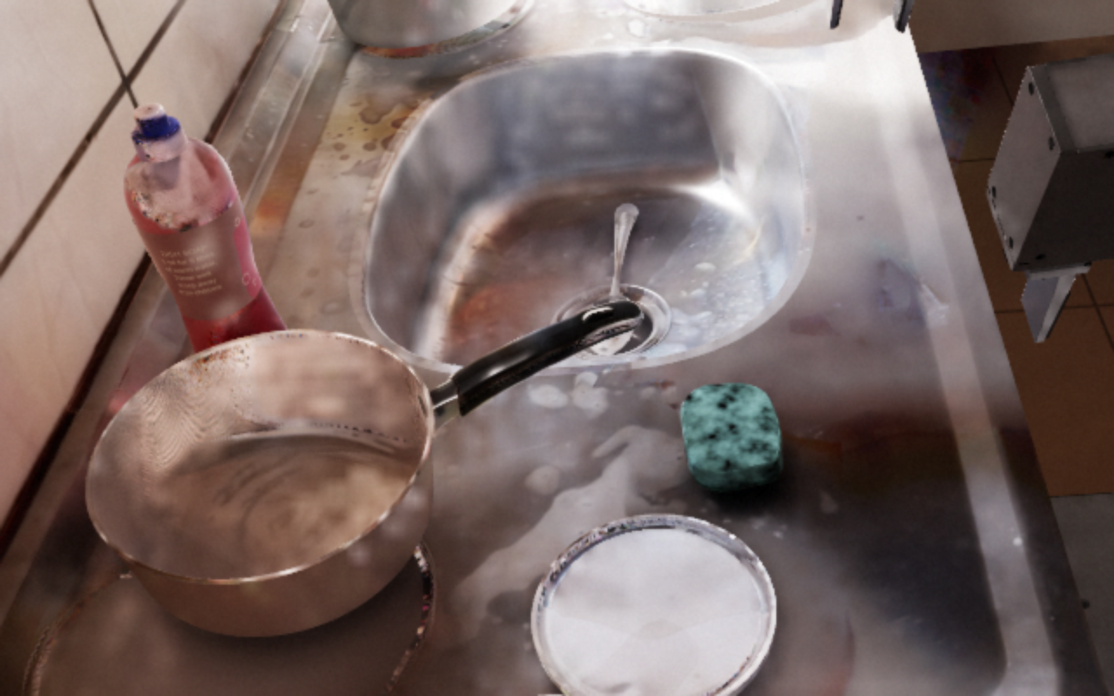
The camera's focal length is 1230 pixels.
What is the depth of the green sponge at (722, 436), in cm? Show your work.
Actual span ≈ 5.5 cm
Edges: (684, 442), (781, 429)
Apparent span = √((781 − 684)² + (442 − 429)²) = 98 px
Depth = focal length × actual span ÷ apparent span = 1230 × 5.5 ÷ 98 = 69.0 cm
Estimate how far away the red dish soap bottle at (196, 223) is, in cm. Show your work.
Actual span ≈ 6.1 cm
Edges: (142, 243), (243, 207)
Apparent span = √((243 − 142)² + (243 − 207)²) = 107 px
Depth = focal length × actual span ÷ apparent span = 1230 × 6.1 ÷ 107 = 70.1 cm
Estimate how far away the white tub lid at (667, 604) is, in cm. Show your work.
Actual span ≈ 12.6 cm
Edges: (533, 604), (776, 604)
Apparent span = 776 − 533 = 243 px
Depth = focal length × actual span ÷ apparent span = 1230 × 12.6 ÷ 243 = 63.8 cm
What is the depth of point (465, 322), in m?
1.066
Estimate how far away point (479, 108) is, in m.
1.126
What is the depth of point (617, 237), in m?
1.116
